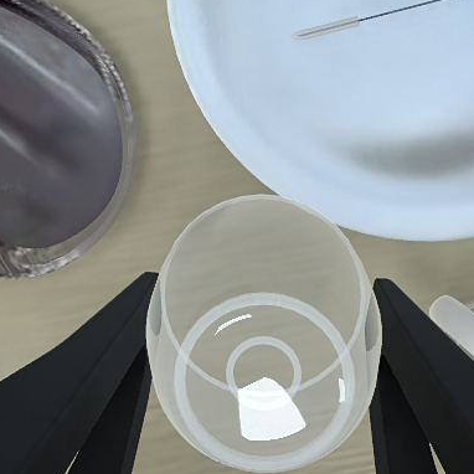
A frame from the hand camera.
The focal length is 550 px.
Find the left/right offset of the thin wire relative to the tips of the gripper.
Right by 1.4cm.

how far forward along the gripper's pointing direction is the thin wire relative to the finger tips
About 17.2cm.

